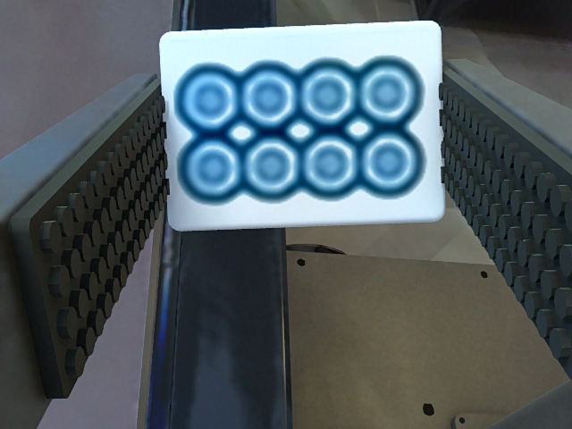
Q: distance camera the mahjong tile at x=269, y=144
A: 11.9 cm
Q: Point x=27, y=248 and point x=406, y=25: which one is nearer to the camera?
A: Point x=27, y=248
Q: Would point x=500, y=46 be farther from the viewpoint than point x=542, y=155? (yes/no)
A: Yes
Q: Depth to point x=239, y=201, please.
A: 12.0 cm
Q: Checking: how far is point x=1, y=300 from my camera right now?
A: 5.8 cm
